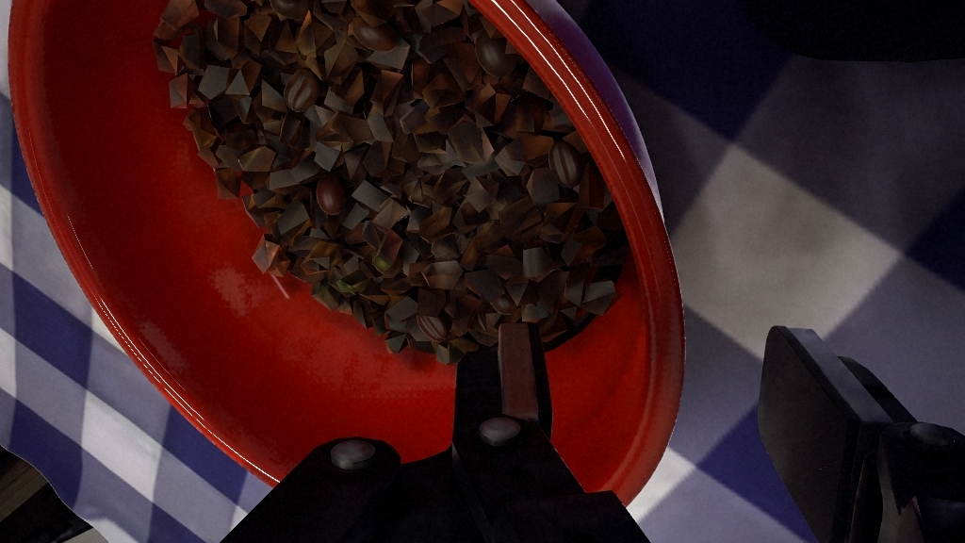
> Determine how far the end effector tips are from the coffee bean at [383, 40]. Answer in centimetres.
8.8 cm
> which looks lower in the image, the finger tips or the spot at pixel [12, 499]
the spot at pixel [12, 499]
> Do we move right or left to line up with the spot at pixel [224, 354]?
left
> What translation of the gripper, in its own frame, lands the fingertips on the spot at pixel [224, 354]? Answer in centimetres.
left: 9.9 cm, then down: 3.6 cm, then forward: 8.6 cm
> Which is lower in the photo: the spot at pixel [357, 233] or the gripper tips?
the gripper tips
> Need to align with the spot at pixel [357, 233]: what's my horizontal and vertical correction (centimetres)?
left: 6.0 cm, then up: 0.2 cm
